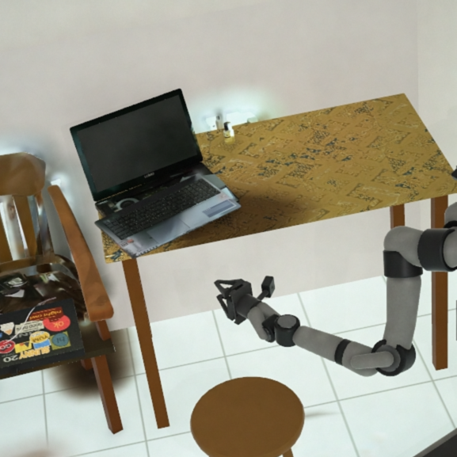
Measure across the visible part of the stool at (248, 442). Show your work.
Actual size ≈ 25.9 cm
Edges: (197, 444), (296, 441)
Size in the image = sqrt((296 - 197)^2 + (444 - 441)^2) = 99 px
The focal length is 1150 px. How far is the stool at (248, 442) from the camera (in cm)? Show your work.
Depth = focal length * actual size / size in the image = 1150 * 25.9 / 99 = 300.9 cm
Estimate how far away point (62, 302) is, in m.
3.63
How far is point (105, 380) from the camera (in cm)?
359.6
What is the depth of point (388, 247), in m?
2.61
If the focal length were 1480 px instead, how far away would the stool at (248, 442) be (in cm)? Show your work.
Depth = focal length * actual size / size in the image = 1480 * 25.9 / 99 = 387.2 cm
